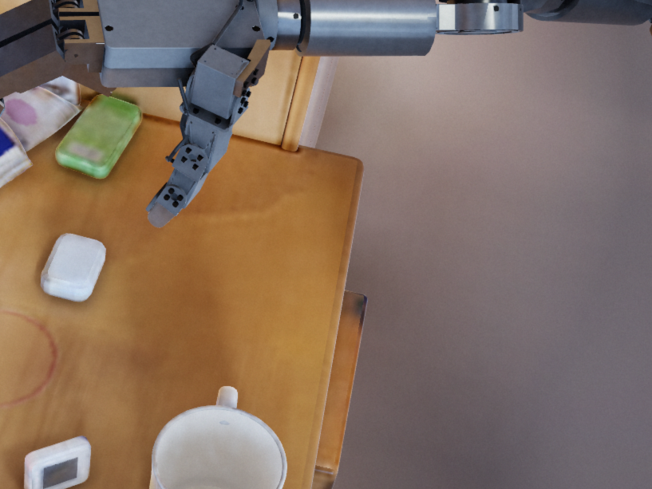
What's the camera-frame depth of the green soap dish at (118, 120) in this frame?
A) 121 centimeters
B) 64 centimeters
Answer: A)
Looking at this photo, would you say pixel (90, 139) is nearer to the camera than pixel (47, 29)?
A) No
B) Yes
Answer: A)
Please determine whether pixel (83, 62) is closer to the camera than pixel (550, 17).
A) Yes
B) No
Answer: A)
